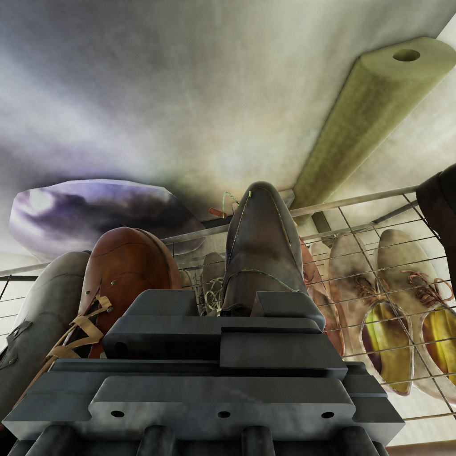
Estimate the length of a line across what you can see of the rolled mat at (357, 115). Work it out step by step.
Actual size ≈ 14.2 cm
Endpoints: (338, 97), (383, 141)
Size in the image = sqrt((383 - 338)^2 + (141 - 97)^2) = 63 px
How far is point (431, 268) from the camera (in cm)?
30.3
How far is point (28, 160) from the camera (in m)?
0.311
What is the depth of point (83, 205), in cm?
34.5
